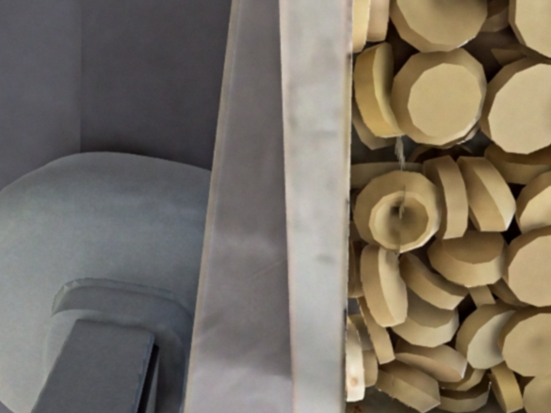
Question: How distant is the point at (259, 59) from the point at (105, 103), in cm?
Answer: 85.7 centimetres

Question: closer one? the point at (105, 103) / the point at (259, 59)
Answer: the point at (259, 59)

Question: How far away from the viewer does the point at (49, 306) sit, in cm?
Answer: 91.2 centimetres

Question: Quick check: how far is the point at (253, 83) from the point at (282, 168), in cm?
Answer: 4.5 centimetres

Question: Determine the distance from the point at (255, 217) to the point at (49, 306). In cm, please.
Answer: 73.6 centimetres

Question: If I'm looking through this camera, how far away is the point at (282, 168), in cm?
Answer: 27.9 centimetres

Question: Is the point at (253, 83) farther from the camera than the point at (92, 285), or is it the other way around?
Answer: the point at (92, 285)

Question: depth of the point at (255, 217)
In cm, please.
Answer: 29.0 centimetres

